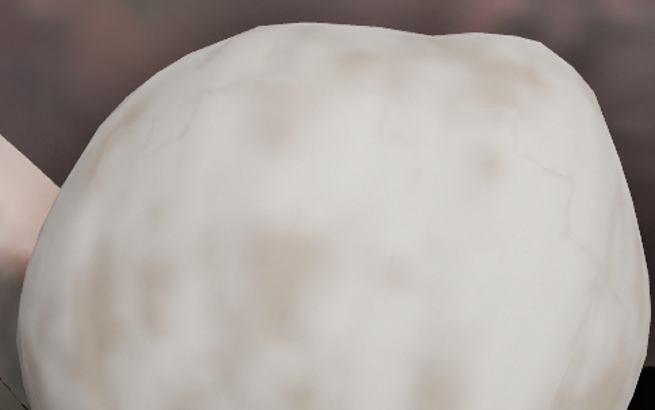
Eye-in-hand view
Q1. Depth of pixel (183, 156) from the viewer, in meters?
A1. 0.077 m.

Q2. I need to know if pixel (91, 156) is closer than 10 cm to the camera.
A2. Yes.

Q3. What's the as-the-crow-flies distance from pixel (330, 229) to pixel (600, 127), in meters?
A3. 0.019 m.

